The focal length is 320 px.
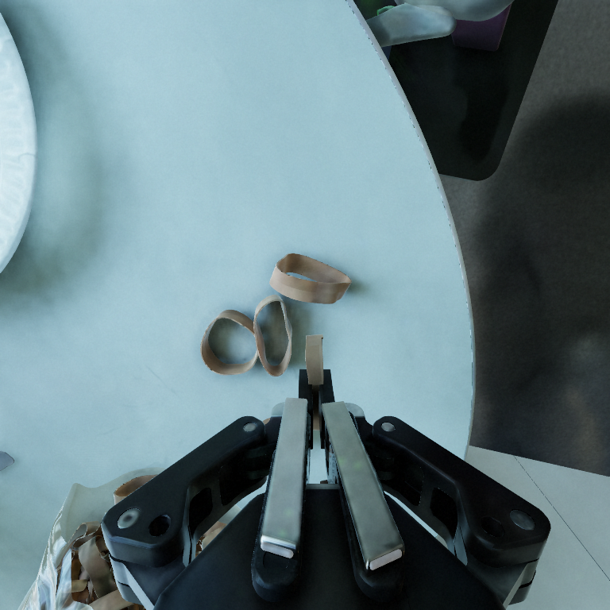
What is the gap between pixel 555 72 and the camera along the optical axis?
3.539 feet

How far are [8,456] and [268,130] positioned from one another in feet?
1.066

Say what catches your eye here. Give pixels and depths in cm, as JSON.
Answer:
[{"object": "rubber band", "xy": [260, 341], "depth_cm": 21.0}]

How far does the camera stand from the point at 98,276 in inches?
8.18

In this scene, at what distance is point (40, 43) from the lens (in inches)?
6.50

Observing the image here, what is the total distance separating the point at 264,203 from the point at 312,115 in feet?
0.179

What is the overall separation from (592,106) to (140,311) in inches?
62.81

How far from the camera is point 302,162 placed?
183 mm

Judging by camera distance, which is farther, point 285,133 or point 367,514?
point 285,133

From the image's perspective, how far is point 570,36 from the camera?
1045mm

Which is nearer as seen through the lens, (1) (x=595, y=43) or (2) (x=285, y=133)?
(2) (x=285, y=133)

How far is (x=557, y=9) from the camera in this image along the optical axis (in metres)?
1.021

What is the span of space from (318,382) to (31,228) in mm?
201

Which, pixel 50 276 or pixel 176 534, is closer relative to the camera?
pixel 176 534

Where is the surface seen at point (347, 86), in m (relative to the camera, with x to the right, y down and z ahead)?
(0.023, -0.117, 0.170)

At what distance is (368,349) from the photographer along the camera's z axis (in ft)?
0.733

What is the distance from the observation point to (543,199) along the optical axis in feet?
3.987

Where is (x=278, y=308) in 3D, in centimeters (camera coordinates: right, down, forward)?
(-1.8, 0.2, 21.4)
